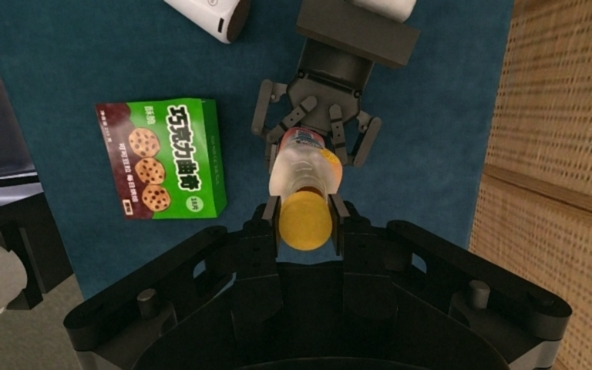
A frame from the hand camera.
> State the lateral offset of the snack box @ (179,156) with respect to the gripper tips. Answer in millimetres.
163 to the left
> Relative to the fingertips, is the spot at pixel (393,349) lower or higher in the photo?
lower
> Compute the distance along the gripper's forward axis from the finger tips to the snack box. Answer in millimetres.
185
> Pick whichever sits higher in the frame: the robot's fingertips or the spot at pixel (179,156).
the spot at pixel (179,156)
